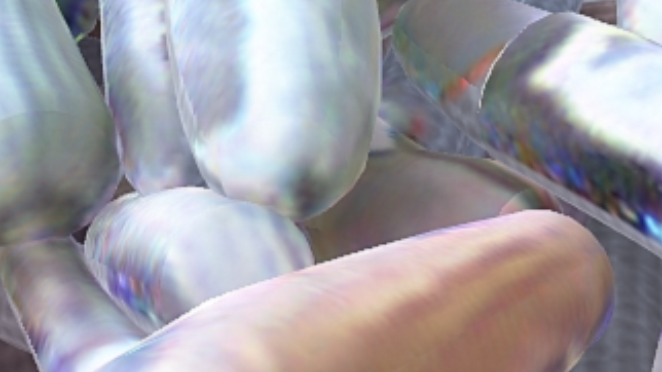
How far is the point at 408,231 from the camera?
284 mm

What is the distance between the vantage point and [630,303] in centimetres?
29.8

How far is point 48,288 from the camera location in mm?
277

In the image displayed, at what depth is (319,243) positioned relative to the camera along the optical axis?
0.30 m

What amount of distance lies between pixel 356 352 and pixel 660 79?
0.12 metres

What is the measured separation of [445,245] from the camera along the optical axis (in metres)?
0.21

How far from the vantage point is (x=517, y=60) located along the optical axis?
0.926 ft

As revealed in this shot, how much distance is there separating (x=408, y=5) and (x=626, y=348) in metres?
0.11

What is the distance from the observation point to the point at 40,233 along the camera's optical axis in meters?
0.29

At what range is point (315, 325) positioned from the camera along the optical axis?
166 mm

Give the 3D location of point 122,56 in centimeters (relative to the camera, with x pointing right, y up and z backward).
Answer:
(-5.1, 3.1, -30.2)

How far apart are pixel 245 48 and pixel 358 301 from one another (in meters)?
0.09

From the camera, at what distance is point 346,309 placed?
0.17 m

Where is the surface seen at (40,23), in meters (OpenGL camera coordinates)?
(-0.071, 0.040, -0.304)

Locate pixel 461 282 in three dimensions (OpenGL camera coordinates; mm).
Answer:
(21, -15, -198)
